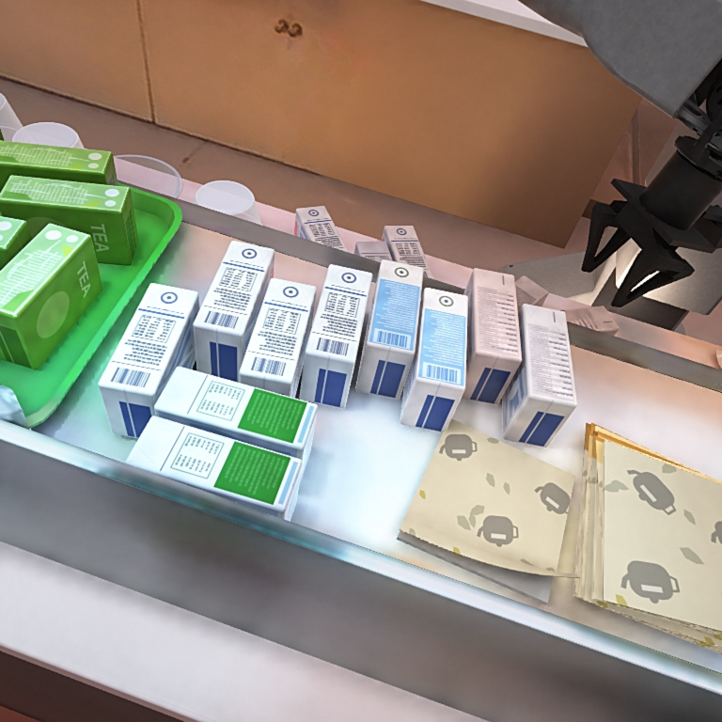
Distance, the green box at (62, 264) to the green plastic tray at (35, 401)? In cm, please. Return JSON. Answer: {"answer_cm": 10.8}
By how much does the camera's distance to the spot at pixel (141, 233) exceed its distance to the green box at (62, 264)? In cm, please. Return JSON. Answer: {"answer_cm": 12.9}
The green plastic tray at (35, 401) is how far from the camera? In cm, please. Return JSON. Answer: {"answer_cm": 46.2}
For the spot at pixel (340, 324) and the spot at pixel (143, 246), whose distance to the camera is larger? Return JSON. Answer: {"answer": "spot at pixel (143, 246)"}
Quick one: depth of the spot at pixel (44, 233)? In cm, please. Return JSON. Answer: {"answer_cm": 49.1}
dist the spot at pixel (254, 375) to the spot at pixel (609, 576)? In cm, please. Return JSON. Answer: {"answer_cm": 27.9}
Looking at this photo, what's the depth of the spot at pixel (254, 375)? In cm, please. Return JSON. Answer: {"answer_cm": 43.5}
Depth to the spot at pixel (609, 576), please. In cm, please. Return JSON. Answer: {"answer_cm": 40.5}
